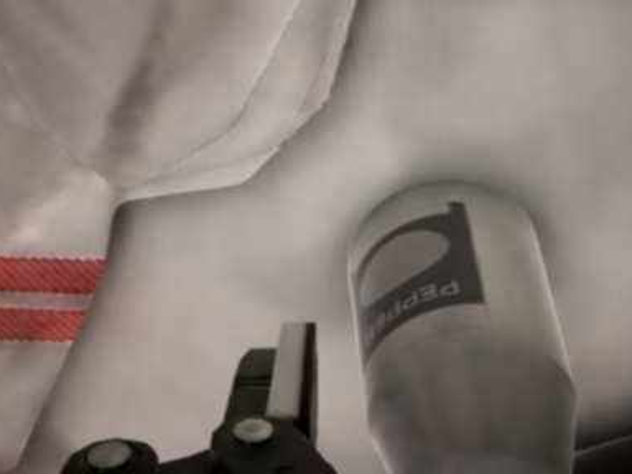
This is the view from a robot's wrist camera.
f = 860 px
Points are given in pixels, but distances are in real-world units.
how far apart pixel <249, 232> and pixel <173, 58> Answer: 5.0 cm
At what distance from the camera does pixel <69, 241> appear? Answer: 18.9 cm
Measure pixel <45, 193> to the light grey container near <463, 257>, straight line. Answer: 8.8 cm
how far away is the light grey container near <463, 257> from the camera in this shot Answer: 16.7 cm
